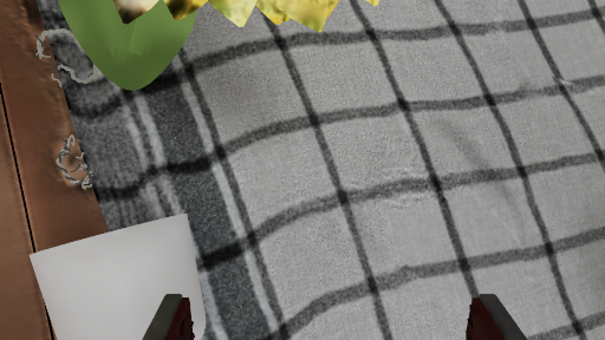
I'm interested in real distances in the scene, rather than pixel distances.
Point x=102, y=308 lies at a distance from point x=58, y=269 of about 0.025 metres.
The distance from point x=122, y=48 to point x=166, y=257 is 0.091 metres.
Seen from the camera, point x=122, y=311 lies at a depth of 0.184 metres.
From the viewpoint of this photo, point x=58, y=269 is 0.184 metres away.
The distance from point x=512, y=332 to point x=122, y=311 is 0.148 metres.
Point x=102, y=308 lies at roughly 0.183 metres from the camera.
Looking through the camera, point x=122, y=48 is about 0.170 metres away.
